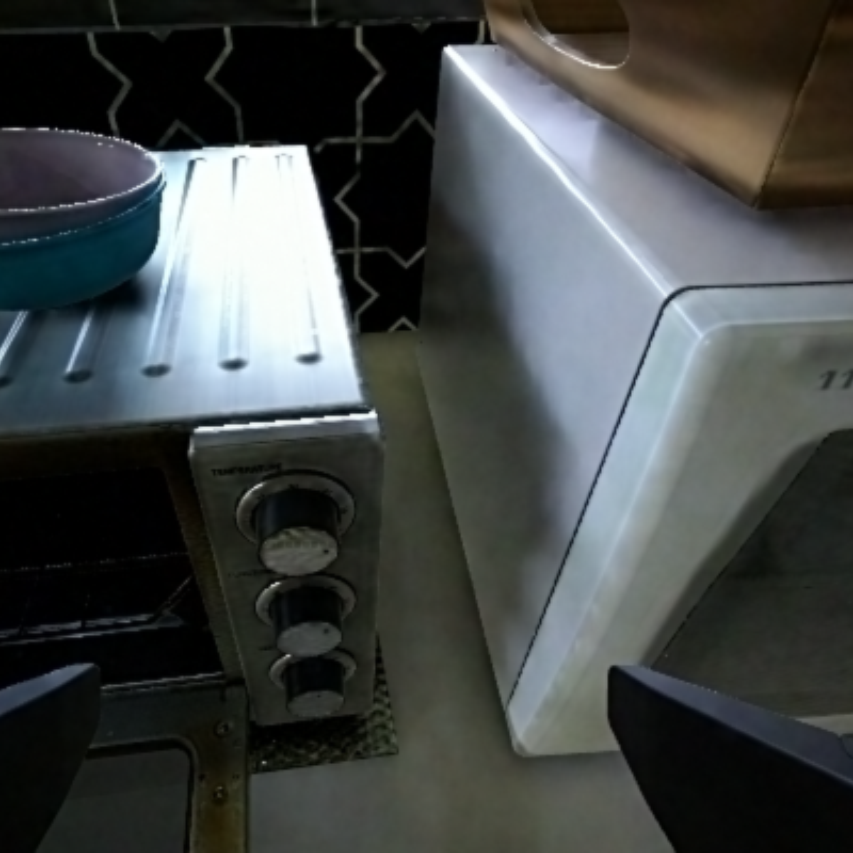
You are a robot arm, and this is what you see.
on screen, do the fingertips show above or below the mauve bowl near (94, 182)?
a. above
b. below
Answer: b. below
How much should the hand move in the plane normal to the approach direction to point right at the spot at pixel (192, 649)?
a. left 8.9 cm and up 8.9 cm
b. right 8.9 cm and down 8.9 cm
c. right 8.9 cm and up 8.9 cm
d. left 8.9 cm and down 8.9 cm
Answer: d. left 8.9 cm and down 8.9 cm
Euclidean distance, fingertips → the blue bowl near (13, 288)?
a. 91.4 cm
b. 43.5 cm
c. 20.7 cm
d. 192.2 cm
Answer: c. 20.7 cm
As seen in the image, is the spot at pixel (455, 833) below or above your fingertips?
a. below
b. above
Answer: a. below
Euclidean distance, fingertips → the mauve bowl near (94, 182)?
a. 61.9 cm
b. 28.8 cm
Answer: b. 28.8 cm
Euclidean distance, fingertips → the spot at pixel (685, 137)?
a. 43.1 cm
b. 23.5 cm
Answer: b. 23.5 cm
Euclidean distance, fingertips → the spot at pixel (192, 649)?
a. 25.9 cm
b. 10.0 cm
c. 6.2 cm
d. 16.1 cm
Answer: a. 25.9 cm
